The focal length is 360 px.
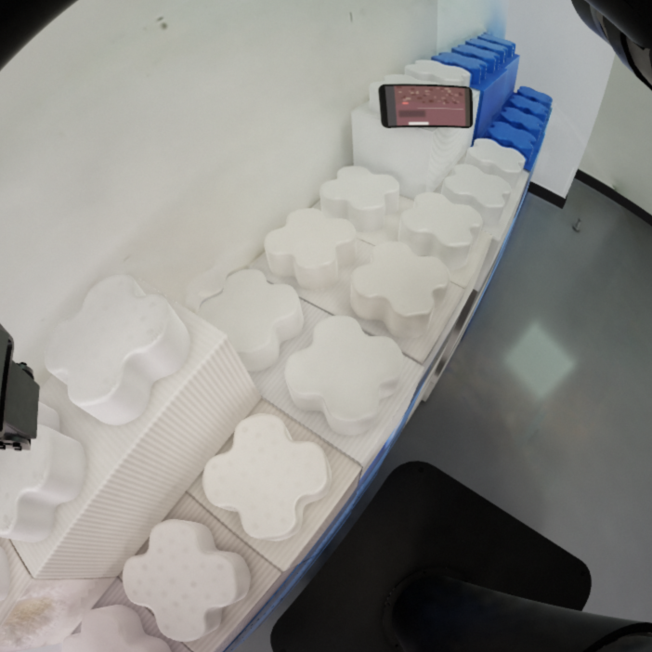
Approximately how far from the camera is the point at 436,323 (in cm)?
49.1

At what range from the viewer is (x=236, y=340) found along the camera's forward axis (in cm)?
43.5

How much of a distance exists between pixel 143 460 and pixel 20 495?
12.0cm

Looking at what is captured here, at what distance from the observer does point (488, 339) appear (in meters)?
1.34

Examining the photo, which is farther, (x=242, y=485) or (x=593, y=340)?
(x=593, y=340)

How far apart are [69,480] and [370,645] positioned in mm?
653

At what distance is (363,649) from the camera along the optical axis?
0.51 metres

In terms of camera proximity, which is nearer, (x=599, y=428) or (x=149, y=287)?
(x=149, y=287)

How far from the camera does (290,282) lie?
1.786ft

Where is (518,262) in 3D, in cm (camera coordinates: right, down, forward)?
(91.7, -32.4, 155.8)

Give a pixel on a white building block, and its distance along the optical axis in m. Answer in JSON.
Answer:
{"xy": [37, 612], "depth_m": 0.215}

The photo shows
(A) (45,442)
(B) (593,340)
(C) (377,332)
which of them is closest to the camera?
(A) (45,442)

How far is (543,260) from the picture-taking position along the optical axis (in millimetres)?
1565

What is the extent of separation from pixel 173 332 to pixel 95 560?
262 mm

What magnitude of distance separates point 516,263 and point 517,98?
84.1 centimetres

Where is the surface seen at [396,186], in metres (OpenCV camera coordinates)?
(0.123, -0.241, 0.590)

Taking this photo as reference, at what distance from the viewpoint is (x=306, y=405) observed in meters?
0.42

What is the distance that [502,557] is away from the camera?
59.1 cm
